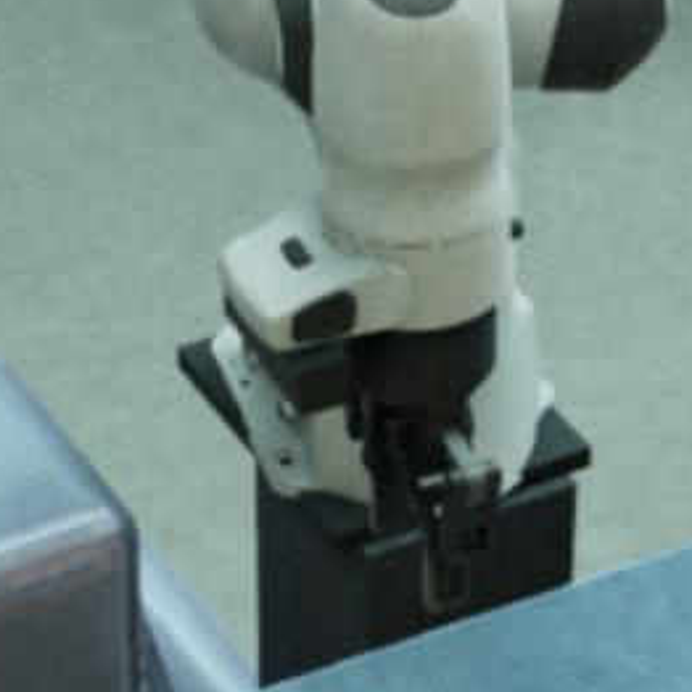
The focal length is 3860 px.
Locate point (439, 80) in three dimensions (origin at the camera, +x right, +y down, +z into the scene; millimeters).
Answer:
(40, -115, 1666)

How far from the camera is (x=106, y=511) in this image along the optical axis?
219.9 cm

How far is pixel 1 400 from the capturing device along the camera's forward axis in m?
2.275

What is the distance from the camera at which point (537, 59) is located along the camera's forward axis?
176.4 cm

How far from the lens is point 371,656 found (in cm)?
214.0

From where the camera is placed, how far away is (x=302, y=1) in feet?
5.678

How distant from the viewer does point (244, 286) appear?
1736mm

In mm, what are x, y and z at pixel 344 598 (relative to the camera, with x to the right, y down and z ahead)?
(-1, 148, 2263)

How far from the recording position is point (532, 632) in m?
2.157

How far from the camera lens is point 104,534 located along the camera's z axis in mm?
2192

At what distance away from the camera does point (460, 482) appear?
1.764m

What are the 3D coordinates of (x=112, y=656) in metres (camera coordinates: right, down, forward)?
(-0.136, 0.180, 2.236)
